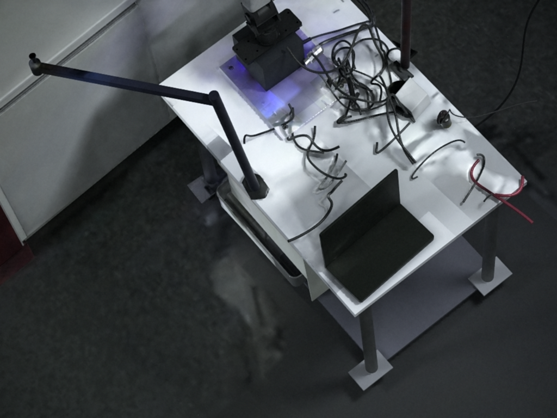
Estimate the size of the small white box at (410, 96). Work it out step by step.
True size ≈ 9.3 cm
Edge pixels: (401, 87), (424, 110)
Apparent size = √((424 - 401)² + (110 - 87)²) = 33 px
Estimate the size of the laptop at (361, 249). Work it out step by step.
True size ≈ 27.5 cm
Edge pixels: (331, 275), (407, 210)
Apparent size = √((407 - 331)² + (275 - 210)²) = 100 px
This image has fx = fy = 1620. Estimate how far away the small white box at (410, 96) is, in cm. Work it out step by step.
Depth = focal length × true size / apparent size = 1620 × 9.3 / 33 = 456.5 cm
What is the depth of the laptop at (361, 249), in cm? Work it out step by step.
Depth = focal length × true size / apparent size = 1620 × 27.5 / 100 = 445.5 cm
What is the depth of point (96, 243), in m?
5.254
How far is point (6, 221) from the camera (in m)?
4.953
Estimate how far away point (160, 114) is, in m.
5.198
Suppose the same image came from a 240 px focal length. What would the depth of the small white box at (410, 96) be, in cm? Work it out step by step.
Depth = focal length × true size / apparent size = 240 × 9.3 / 33 = 67.6 cm
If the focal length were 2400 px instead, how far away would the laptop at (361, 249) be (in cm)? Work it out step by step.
Depth = focal length × true size / apparent size = 2400 × 27.5 / 100 = 660.0 cm
